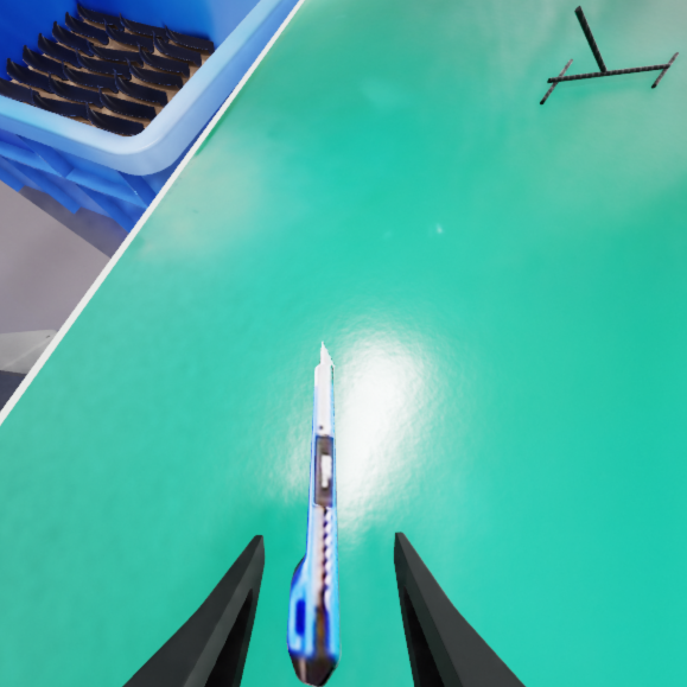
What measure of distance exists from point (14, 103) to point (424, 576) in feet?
1.417

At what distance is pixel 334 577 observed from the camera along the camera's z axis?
0.384 ft

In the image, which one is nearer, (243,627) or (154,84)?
(243,627)

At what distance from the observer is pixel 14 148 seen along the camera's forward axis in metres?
0.277

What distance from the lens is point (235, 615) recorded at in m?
0.074

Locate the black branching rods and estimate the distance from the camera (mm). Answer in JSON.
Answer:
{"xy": [598, 61], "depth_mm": 226}

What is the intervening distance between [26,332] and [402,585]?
1150 millimetres

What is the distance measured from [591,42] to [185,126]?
347 mm

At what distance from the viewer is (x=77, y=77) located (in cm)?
41.1

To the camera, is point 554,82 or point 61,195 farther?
point 61,195

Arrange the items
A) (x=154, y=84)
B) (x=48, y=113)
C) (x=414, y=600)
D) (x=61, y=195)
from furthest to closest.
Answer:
1. (x=154, y=84)
2. (x=61, y=195)
3. (x=48, y=113)
4. (x=414, y=600)

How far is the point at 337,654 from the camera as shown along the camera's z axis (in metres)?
0.109

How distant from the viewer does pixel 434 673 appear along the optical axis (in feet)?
0.244

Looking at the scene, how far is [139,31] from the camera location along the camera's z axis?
17.92 inches

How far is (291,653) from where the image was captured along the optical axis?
0.356ft

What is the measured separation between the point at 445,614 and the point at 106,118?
0.669 meters

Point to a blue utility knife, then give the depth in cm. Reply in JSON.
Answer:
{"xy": [318, 624], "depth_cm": 11.2}

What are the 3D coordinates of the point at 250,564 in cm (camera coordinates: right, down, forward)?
(-3.3, 7.6, 8.5)

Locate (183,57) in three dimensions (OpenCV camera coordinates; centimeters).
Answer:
(-29.4, -51.4, 43.9)
